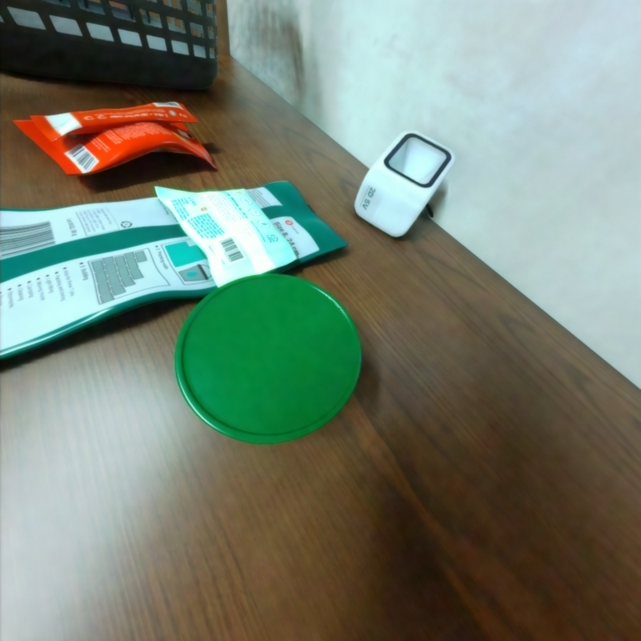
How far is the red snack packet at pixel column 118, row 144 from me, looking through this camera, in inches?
8 in
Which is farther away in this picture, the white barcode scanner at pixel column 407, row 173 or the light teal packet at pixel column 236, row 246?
The white barcode scanner
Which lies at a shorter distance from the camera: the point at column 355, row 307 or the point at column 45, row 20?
The point at column 355, row 307
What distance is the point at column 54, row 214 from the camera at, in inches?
6 in
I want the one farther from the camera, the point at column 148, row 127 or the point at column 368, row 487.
The point at column 148, row 127
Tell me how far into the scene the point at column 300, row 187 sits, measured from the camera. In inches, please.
12 in
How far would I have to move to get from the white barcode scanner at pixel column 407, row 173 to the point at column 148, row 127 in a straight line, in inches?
13 in
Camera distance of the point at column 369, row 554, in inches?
4 in
